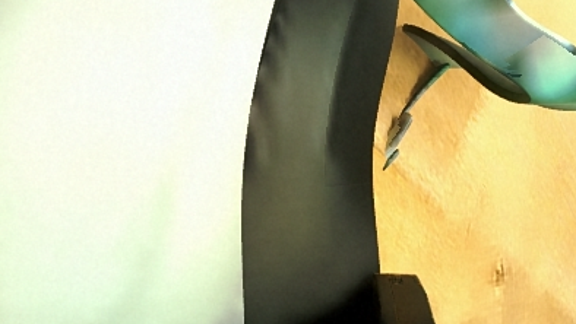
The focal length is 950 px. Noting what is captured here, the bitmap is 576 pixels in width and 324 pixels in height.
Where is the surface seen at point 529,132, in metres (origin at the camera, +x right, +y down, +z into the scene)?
(0.088, -0.011, 0.347)

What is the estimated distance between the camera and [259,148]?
139mm

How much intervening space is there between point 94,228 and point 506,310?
0.845 feet

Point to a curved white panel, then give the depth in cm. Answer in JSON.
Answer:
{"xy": [189, 247], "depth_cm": 12.3}

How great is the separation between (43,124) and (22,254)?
0.015 m

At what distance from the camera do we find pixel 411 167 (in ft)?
0.967

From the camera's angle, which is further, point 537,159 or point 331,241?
point 537,159

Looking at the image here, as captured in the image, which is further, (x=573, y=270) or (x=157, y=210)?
(x=573, y=270)

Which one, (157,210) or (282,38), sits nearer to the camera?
(157,210)

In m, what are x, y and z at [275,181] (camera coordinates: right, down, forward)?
(-0.002, 0.003, 0.139)

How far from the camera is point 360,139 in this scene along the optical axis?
156 mm

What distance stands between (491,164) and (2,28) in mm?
248

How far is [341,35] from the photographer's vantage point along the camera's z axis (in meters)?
0.152

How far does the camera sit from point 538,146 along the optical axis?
35.2 centimetres

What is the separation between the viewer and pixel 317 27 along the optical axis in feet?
0.493

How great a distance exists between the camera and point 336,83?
0.490ft

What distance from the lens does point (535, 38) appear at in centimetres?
21.3
